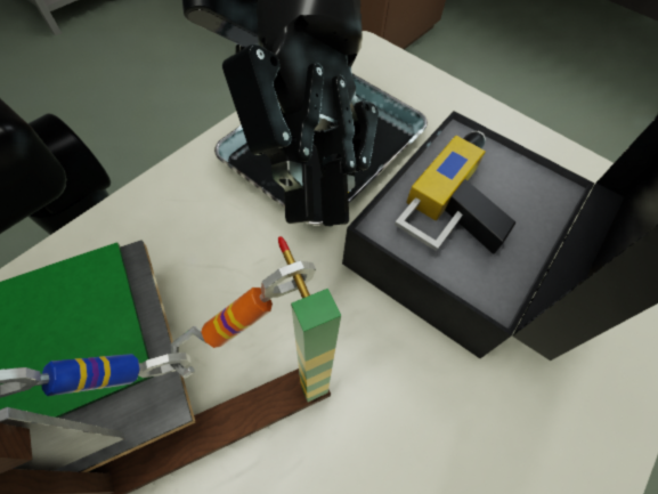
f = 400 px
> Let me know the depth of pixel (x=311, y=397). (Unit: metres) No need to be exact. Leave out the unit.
0.34
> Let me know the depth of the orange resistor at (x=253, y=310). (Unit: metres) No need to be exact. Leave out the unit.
0.22
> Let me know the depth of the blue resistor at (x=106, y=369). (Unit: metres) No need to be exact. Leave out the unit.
0.22
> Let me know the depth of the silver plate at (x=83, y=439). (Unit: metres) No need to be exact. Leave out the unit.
0.23
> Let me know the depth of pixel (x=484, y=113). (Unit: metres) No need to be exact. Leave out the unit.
0.57
